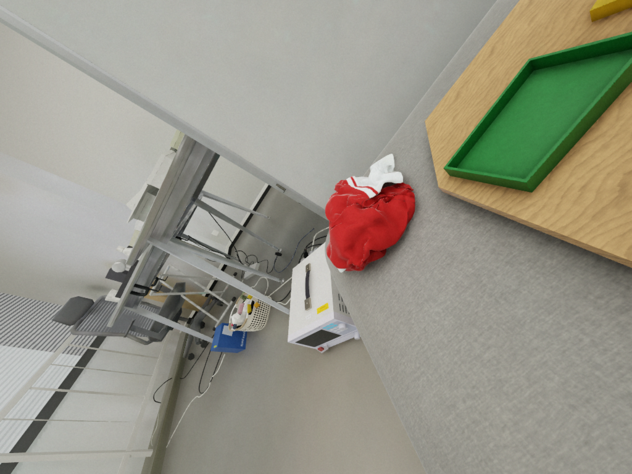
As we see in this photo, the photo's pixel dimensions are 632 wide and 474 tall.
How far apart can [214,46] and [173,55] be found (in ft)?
0.30

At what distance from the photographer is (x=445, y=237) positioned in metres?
0.26

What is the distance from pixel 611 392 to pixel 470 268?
0.368 feet

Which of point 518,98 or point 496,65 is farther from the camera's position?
point 496,65

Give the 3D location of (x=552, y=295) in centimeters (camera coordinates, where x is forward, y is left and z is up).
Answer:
(17.1, -18.7, -4.6)

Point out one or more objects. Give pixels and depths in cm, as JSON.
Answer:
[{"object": "dish", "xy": [582, 89], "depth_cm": 18.2}]

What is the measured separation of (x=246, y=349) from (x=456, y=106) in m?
1.57

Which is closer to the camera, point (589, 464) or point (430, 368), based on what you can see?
point (589, 464)

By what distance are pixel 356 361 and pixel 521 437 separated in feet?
2.01

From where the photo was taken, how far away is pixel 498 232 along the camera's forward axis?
0.21 m

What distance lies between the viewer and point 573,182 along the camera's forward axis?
16.4 cm

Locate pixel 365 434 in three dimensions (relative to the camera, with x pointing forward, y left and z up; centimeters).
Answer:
(59.0, -13.5, -54.2)

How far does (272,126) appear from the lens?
599 mm

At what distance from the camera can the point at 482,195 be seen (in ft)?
0.70

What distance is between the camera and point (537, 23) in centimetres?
24.9

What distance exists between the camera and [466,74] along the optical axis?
307 millimetres

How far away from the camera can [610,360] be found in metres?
0.14

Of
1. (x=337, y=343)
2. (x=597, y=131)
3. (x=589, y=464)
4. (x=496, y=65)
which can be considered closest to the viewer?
(x=589, y=464)
